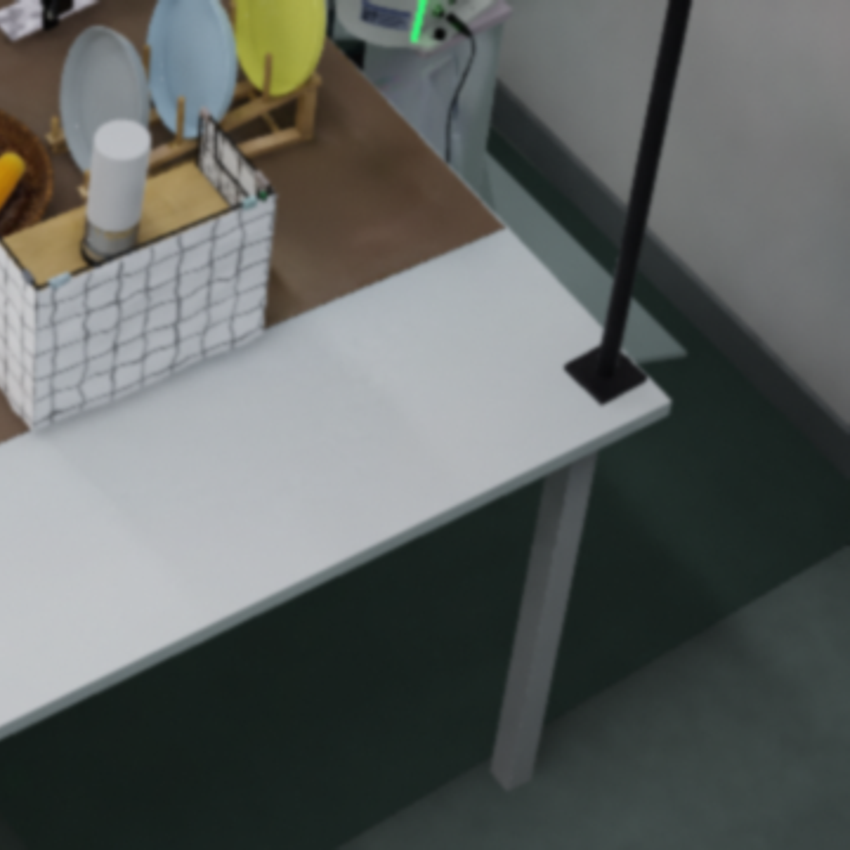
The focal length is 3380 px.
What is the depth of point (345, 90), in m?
4.219
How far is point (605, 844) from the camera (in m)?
4.399
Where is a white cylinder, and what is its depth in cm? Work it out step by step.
Position in the image: (109, 192)
Endpoints: (112, 231), (124, 120)
Size in pixels = √((124 - 112)² + (231 - 120)²) = 112 px
Real size ≈ 12.8 cm
Distance = focal length × real size / size in pixels = 3380 × 12.8 / 112 = 386.3 cm
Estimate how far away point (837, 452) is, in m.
4.801
